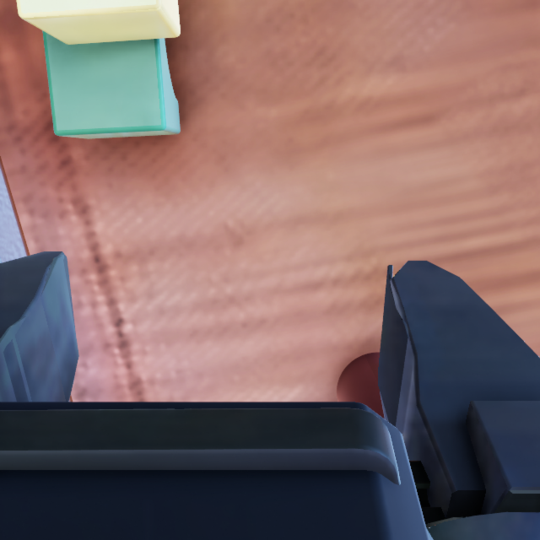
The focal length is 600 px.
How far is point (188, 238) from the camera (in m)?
0.194
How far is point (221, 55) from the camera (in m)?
0.183
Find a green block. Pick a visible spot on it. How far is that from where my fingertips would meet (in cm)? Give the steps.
Where the fingertips would meet: at (231, 316), depth ~ 10.4 cm
Green block: at (98, 84), depth ~ 15.6 cm
Ahead = object depth - fingertip depth = 15.6 - 10.4 = 5.2 cm
Right of the fingertips ~ -3.8 cm
Down from the fingertips ~ -5.6 cm
Distance = sqrt(ahead**2 + right**2 + down**2) = sqrt(5.2**2 + (-3.8)**2 + (-5.6)**2) = 8.5 cm
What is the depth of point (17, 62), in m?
0.183
